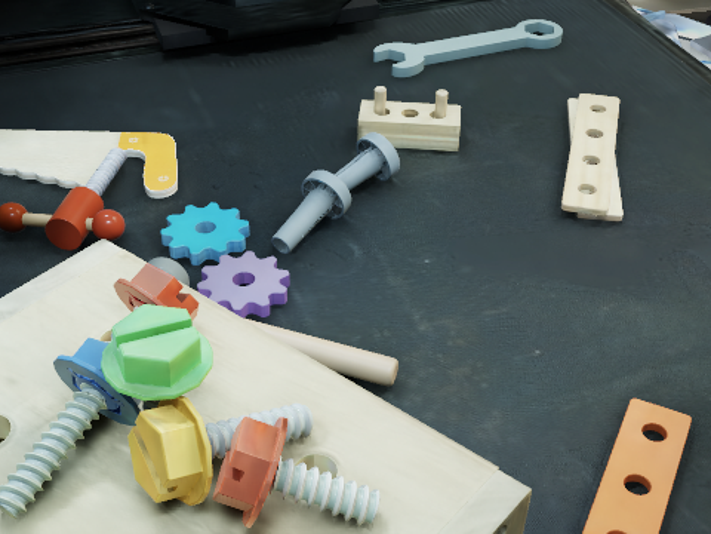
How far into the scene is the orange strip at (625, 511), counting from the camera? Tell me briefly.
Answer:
Approximately 18.4 inches.
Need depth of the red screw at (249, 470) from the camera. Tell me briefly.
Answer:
11.4 inches.
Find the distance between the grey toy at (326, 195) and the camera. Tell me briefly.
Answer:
Somewhere near 25.0 inches.
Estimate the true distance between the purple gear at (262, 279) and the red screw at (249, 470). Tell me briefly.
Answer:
About 12.0 inches, straight-line.
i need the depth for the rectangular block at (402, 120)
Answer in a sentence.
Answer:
The camera is 28.1 inches from the rectangular block at (402, 120).
